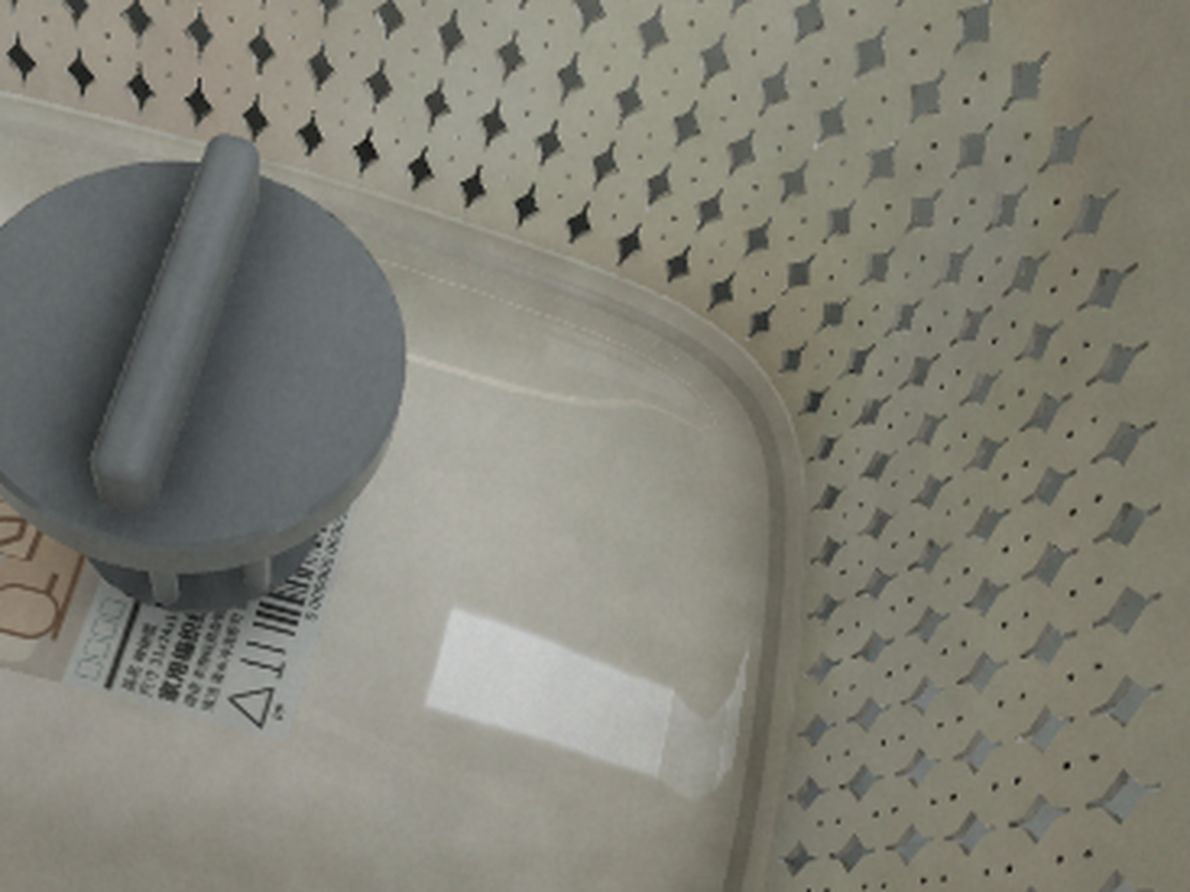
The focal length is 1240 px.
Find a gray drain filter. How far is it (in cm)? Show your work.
Position in the image: (228, 316)
Endpoints: (9, 220), (344, 509)
Size in the image = sqrt((344 - 9)^2 + (509 - 220)^2) = 442 px
Actual size ≈ 6.6 cm
Depth = focal length * actual size / size in the image = 1240 * 6.6 / 442 = 18.5 cm
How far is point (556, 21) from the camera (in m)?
0.24
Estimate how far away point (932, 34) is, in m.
0.21
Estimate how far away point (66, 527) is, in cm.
16.9
